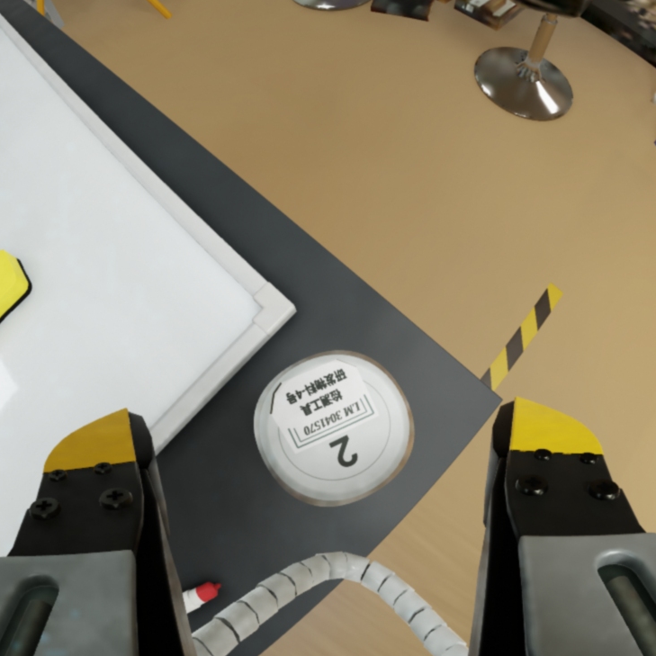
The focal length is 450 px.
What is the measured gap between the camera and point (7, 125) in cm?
43.5

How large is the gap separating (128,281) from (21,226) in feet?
0.549

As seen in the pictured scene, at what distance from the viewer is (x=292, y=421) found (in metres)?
0.135

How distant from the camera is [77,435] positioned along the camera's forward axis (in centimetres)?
8.9

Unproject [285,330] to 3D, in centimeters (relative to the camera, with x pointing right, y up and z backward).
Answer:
(-3.4, -0.2, -35.8)

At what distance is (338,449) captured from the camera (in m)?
0.133

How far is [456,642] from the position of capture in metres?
0.103

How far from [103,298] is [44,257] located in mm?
94

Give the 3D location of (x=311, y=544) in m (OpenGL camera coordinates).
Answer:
(-0.014, -0.167, -0.315)

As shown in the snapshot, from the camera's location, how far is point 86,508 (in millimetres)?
62

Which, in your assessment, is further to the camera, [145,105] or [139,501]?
[145,105]

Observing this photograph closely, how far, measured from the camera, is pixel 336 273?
369mm

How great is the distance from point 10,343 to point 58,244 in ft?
0.357

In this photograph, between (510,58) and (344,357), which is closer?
(344,357)

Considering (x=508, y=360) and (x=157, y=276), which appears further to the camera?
(x=508, y=360)

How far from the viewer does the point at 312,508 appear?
1.057 ft

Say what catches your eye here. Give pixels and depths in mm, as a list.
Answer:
- grey metallic cylinder (354, 424): 135 mm

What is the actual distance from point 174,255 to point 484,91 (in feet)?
4.427
